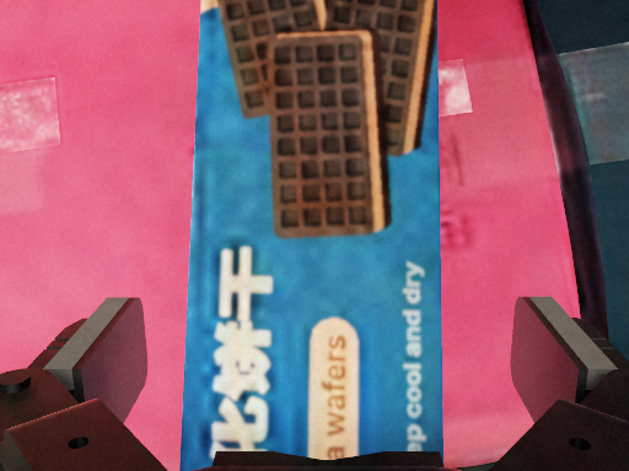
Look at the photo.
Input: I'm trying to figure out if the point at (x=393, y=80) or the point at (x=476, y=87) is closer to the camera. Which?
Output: the point at (x=393, y=80)
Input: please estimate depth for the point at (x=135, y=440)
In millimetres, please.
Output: about 79 mm
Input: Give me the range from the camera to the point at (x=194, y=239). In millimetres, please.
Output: about 136 mm
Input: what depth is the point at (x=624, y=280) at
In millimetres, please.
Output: about 260 mm
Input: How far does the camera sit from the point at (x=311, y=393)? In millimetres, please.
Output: about 132 mm
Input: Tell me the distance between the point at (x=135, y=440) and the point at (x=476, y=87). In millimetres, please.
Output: about 229 mm
